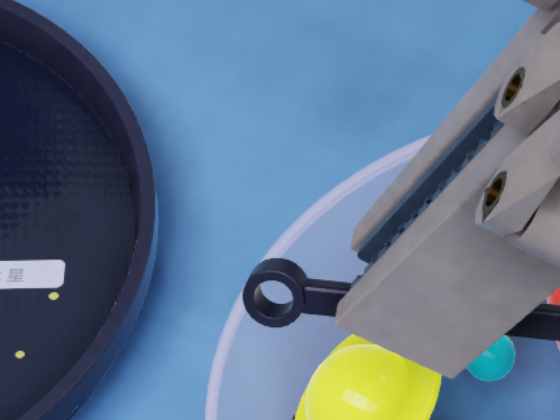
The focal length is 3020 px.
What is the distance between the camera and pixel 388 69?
561mm

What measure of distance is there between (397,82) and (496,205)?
0.179m

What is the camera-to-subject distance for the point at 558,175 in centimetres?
37.2

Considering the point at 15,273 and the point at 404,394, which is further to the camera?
the point at 15,273

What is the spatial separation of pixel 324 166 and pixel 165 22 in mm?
48

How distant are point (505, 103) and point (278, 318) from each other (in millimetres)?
73

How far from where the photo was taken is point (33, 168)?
1.787 ft

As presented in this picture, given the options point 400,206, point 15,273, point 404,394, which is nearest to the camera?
point 400,206

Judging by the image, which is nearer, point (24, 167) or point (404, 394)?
point (404, 394)

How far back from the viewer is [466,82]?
558 mm

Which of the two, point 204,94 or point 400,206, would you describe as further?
point 204,94

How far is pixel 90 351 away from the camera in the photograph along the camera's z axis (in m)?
0.507

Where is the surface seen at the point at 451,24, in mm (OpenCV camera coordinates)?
(32, -35, 568)

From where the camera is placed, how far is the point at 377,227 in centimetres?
44.8

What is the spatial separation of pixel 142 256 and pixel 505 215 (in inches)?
5.87

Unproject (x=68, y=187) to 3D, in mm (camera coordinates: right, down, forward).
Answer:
(-38, -4, 541)

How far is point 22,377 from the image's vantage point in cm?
51.4

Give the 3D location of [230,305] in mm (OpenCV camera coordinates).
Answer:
(-9, 17, 527)

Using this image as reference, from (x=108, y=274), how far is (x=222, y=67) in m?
0.056

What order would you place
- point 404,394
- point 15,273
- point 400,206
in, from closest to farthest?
point 400,206 → point 404,394 → point 15,273

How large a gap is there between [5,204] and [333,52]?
2.77 inches

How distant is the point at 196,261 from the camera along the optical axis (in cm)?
53.4

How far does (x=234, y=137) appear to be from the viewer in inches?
21.77
